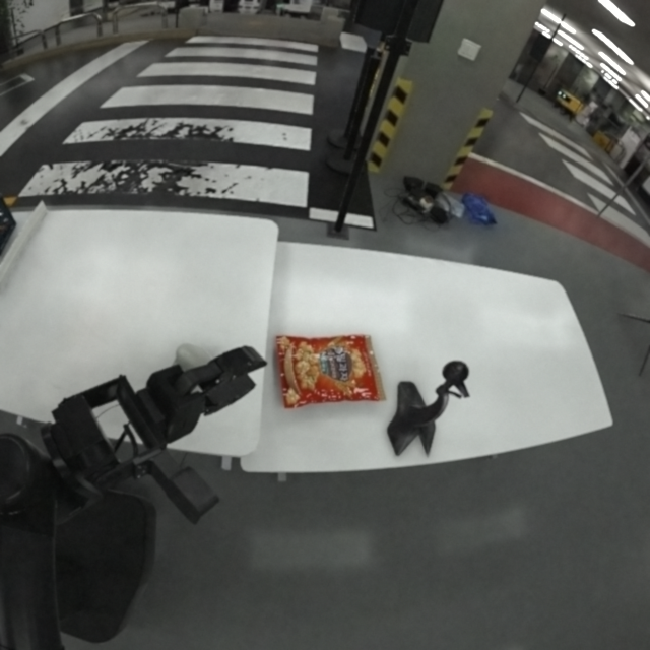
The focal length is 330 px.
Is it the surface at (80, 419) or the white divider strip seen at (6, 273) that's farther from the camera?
white divider strip seen at (6, 273)
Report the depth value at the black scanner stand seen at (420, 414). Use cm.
66
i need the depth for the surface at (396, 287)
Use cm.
89
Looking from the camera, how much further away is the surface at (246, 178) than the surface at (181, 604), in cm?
120
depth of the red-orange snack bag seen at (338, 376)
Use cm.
67
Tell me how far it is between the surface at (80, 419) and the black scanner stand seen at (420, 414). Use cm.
60
